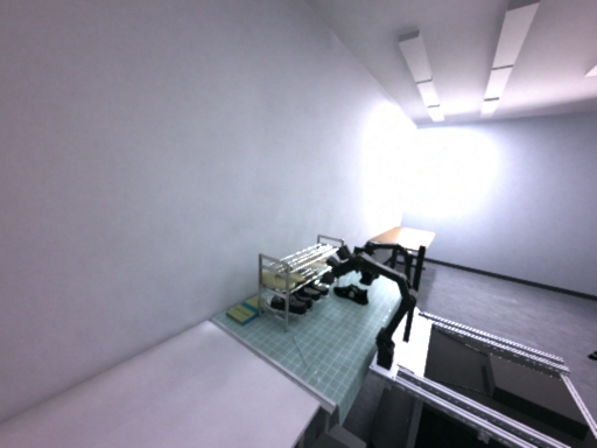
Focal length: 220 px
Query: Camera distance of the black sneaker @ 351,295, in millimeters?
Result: 1583 millimetres.
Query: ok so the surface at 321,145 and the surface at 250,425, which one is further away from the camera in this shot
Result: The surface at 321,145.
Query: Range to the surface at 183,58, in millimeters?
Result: 966 millimetres.
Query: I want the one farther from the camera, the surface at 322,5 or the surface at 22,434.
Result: The surface at 322,5.
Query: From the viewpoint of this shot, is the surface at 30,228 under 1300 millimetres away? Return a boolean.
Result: True
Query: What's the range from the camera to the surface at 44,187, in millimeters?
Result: 715 millimetres.
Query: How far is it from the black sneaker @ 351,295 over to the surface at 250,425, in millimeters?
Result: 1003 millimetres.
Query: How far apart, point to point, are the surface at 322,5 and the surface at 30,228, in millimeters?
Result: 1981 millimetres.
